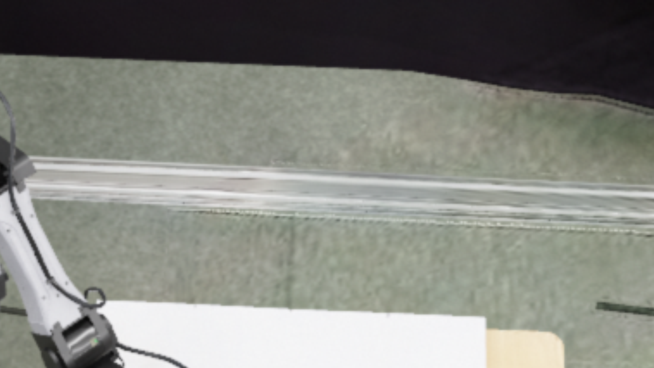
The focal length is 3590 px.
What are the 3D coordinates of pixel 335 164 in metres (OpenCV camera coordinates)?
(0.013, -0.030, 5.614)

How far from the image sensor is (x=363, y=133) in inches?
222.52

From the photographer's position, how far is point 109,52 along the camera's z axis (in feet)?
18.715

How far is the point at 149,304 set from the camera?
181.57 inches

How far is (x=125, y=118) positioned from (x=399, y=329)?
45.61 inches

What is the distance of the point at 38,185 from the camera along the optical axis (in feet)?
18.149

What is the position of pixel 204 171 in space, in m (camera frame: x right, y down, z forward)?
(-0.190, -0.019, 5.561)

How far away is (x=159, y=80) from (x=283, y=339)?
1.184 m

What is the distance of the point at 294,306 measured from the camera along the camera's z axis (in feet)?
17.899

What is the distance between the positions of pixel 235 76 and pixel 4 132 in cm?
38.0

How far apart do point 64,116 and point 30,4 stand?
0.624ft

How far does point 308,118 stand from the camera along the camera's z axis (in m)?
5.666

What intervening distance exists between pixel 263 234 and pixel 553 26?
0.551 m

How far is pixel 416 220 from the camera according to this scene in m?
5.559

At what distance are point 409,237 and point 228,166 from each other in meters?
0.301

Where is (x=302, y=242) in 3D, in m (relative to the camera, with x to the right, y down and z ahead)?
(-0.037, 0.090, 5.525)

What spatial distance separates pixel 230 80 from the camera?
5704mm

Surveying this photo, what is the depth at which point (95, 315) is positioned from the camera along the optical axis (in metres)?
4.255
